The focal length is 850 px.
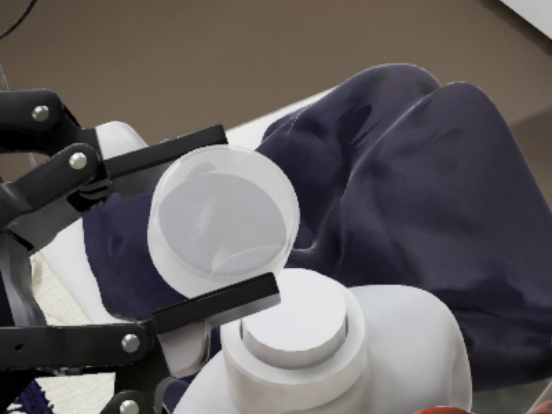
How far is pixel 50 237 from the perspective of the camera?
28.0 centimetres

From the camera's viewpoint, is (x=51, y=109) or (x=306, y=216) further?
(x=306, y=216)

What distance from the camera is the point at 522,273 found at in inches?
23.29

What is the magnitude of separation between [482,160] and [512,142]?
0.111 feet

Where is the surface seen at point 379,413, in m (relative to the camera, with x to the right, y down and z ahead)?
(0.043, 0.085, 0.346)

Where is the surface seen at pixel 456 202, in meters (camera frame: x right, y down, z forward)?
(0.129, -0.003, 0.603)

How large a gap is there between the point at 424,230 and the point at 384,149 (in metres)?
0.083

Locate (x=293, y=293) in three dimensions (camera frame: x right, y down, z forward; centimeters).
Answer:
(0.7, 3.4, 33.3)

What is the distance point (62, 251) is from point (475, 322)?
0.366 m

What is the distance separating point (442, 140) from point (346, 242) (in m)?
0.104

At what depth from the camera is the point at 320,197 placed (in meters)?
0.683

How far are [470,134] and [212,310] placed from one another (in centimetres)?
41.4

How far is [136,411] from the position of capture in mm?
238

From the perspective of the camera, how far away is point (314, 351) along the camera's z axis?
1.040 feet

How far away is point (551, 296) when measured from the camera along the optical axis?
1.905 ft

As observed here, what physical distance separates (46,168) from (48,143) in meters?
0.012

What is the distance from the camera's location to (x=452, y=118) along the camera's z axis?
626 millimetres

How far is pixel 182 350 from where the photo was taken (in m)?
0.248

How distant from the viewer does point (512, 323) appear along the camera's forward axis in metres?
0.549
